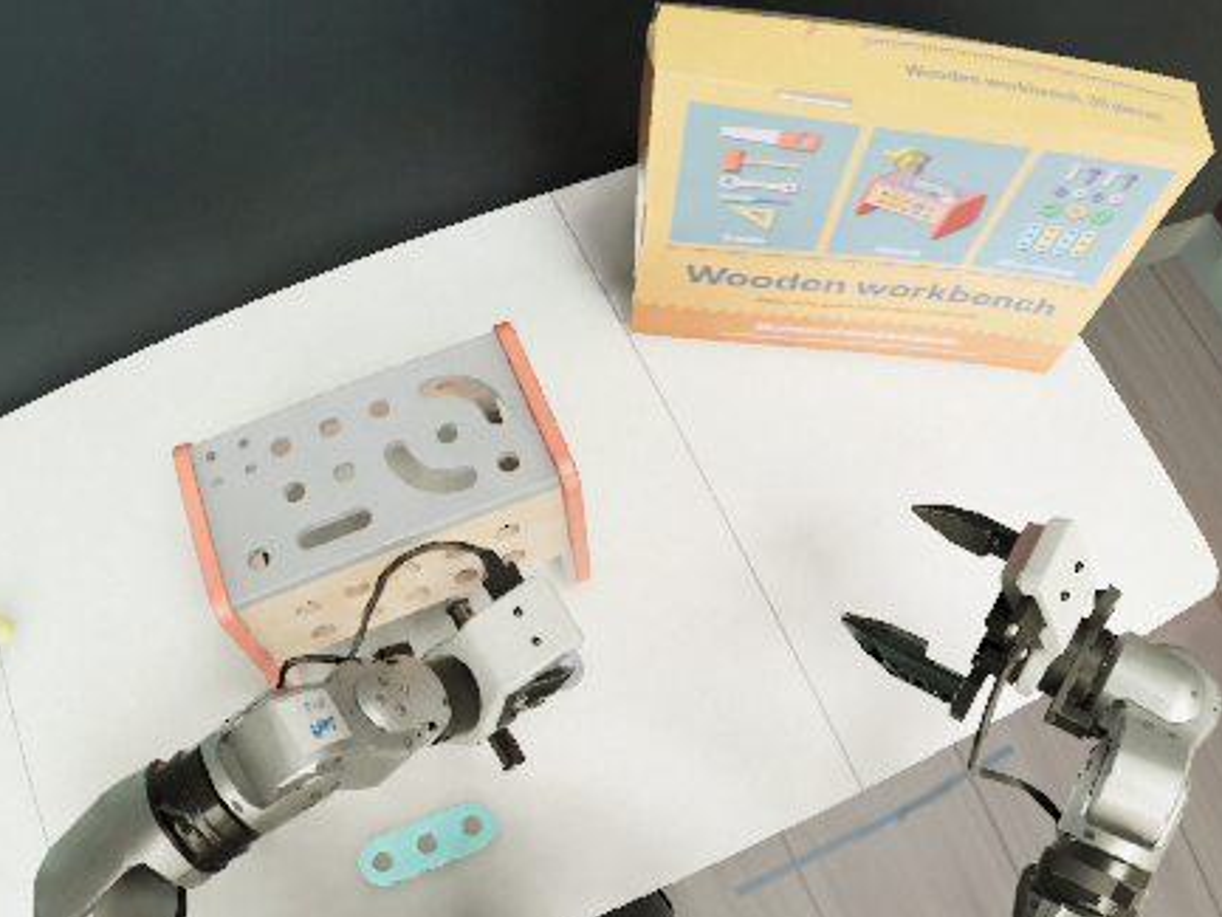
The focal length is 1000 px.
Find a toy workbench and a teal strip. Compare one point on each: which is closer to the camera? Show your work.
Toy workbench: pixel (252, 461), depth ≈ 61.5 cm
Teal strip: pixel (413, 856), depth ≈ 68.7 cm
Compare the depths: 61.5 < 68.7
Answer: toy workbench
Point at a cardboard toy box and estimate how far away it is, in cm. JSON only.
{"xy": [1028, 159], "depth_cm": 58.3}
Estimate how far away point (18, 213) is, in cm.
62.8
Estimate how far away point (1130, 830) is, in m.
0.46
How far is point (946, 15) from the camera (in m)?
0.88
